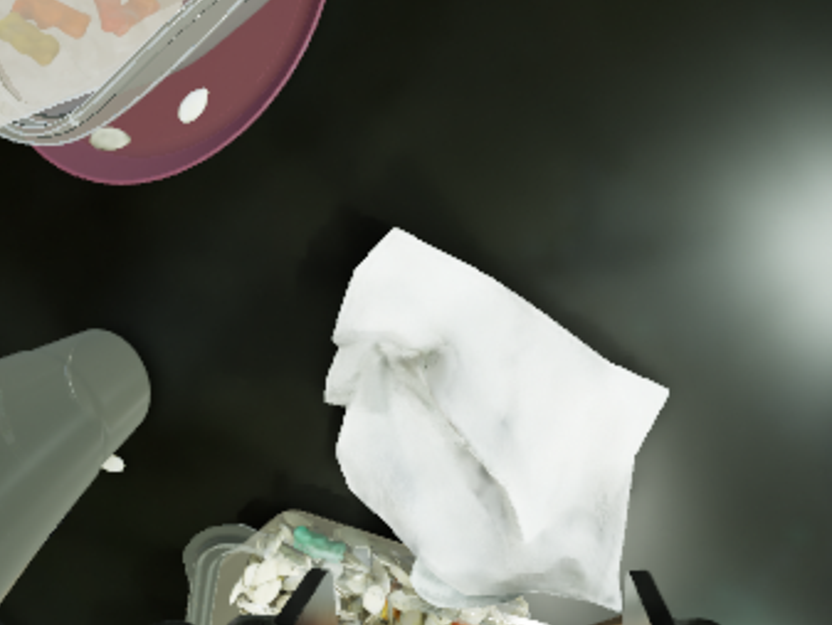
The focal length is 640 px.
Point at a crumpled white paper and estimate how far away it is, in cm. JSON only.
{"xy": [499, 510], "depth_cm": 29.6}
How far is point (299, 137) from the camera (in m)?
0.259
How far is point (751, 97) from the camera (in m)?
0.254
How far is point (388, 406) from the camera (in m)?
0.295
